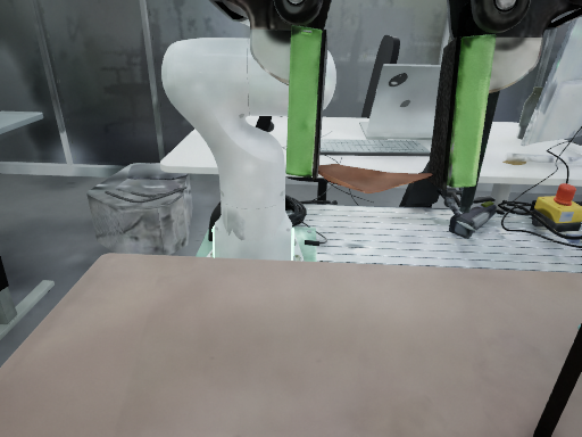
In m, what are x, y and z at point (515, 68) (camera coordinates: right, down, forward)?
(0.055, -0.037, 0.100)

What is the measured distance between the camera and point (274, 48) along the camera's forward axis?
4.15 inches

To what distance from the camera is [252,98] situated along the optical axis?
57.9 centimetres

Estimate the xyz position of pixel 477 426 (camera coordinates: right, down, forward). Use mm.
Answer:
(153, 169, 332)

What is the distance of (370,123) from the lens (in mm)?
1305

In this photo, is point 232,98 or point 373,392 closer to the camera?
point 373,392

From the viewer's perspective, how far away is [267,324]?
1.433 ft

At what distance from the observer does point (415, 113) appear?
1252 mm

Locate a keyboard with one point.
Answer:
(366, 145)

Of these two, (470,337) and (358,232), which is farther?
(358,232)

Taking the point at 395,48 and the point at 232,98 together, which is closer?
the point at 232,98

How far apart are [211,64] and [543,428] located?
0.54 m

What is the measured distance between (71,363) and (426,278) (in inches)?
16.15

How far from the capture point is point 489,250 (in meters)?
0.86

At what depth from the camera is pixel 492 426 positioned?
0.33 meters

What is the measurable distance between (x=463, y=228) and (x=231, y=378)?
702mm

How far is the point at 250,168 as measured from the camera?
2.036ft

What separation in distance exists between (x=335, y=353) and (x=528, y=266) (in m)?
0.59
